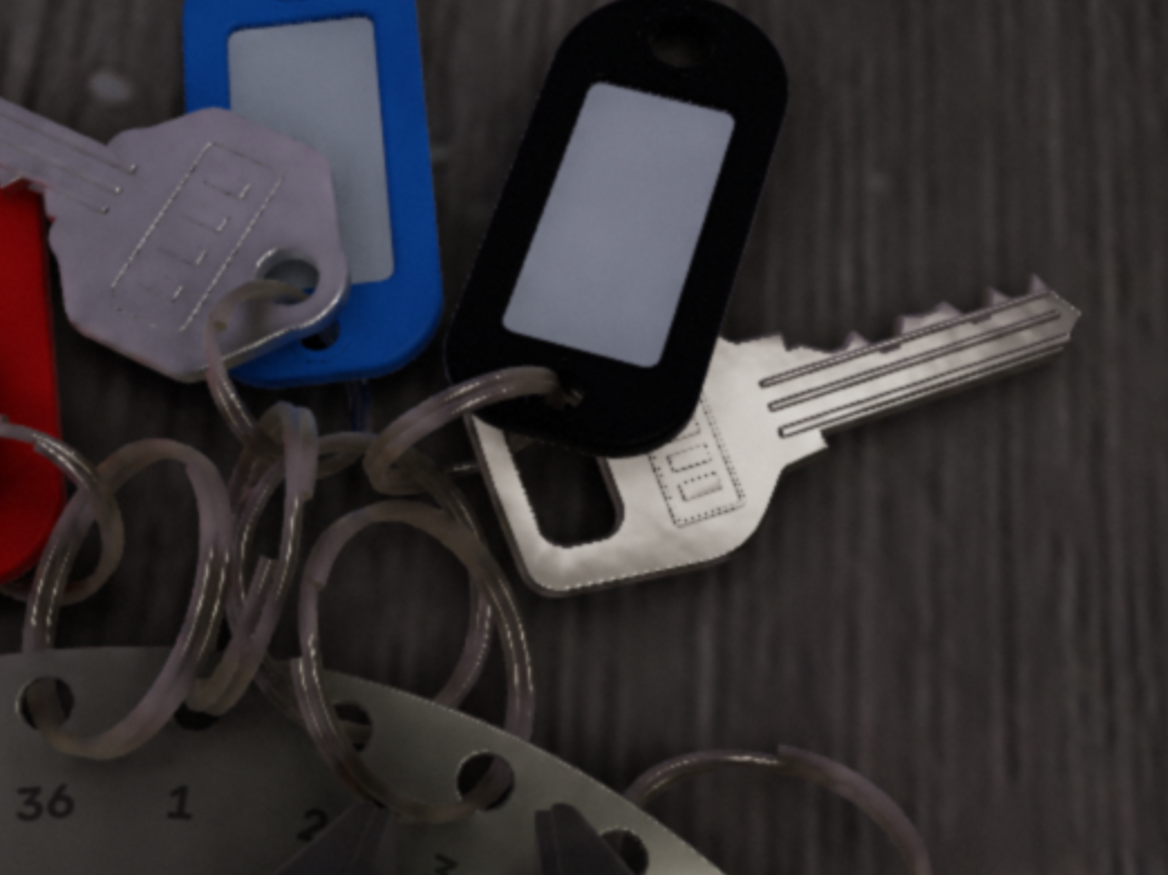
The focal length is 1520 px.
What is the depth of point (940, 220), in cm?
14.2
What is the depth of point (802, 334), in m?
0.138
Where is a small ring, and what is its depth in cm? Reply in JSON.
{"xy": [435, 406], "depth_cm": 11.6}
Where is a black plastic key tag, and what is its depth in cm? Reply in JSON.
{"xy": [658, 166], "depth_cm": 13.6}
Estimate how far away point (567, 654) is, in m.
0.129
